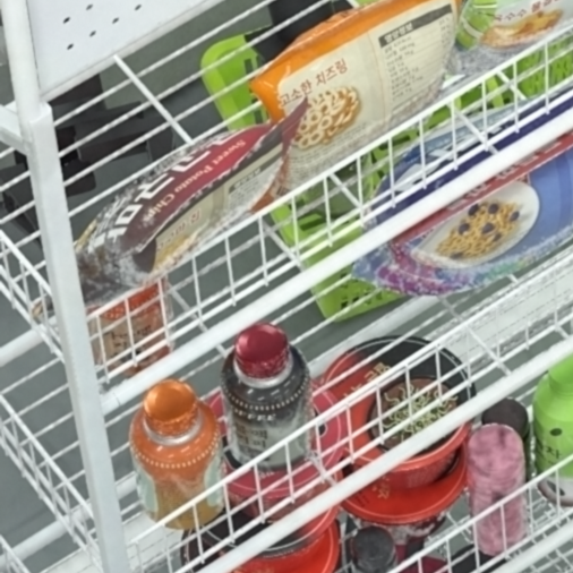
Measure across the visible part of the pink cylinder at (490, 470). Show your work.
Actual span ≈ 4.6 cm
Edge pixels: (466, 472), (525, 468)
Span in the image = √((525 − 466)² + (472 − 468)²) = 59 px
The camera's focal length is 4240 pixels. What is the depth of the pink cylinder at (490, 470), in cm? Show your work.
Depth = focal length × actual span ÷ span in the image = 4240 × 4.6 ÷ 59 = 330.6 cm
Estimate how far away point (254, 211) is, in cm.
289.8
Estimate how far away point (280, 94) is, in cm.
276.6
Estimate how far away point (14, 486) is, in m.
3.885
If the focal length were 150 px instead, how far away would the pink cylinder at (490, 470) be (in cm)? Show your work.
Depth = focal length × actual span ÷ span in the image = 150 × 4.6 ÷ 59 = 11.7 cm
